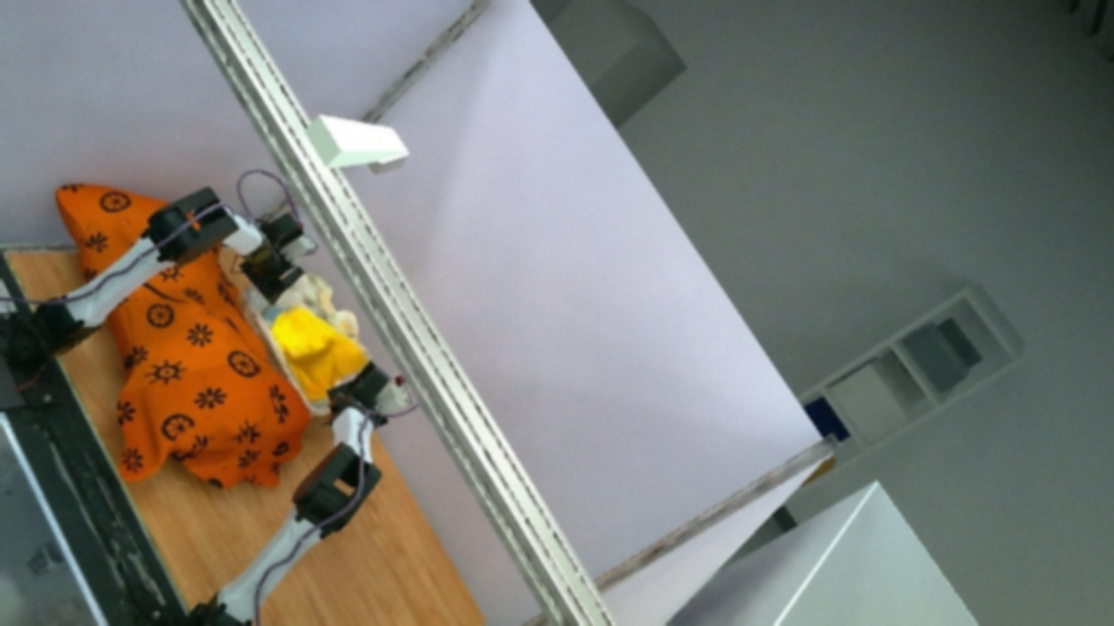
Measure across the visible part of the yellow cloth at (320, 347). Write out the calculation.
Physical size ≈ 18.9 cm
Endpoints: (297, 307), (337, 378)
Apparent size = sqrt((337 - 297)^2 + (378 - 307)^2) = 81 px
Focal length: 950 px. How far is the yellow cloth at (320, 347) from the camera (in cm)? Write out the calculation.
Distance from the camera = focal length * physical size / apparent size = 950 * 18.9 / 81 = 221.7 cm
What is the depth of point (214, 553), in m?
1.798
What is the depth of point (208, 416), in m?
1.789
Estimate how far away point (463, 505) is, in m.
2.270
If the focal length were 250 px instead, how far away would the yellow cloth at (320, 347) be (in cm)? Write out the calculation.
Distance from the camera = focal length * physical size / apparent size = 250 * 18.9 / 81 = 58.3 cm
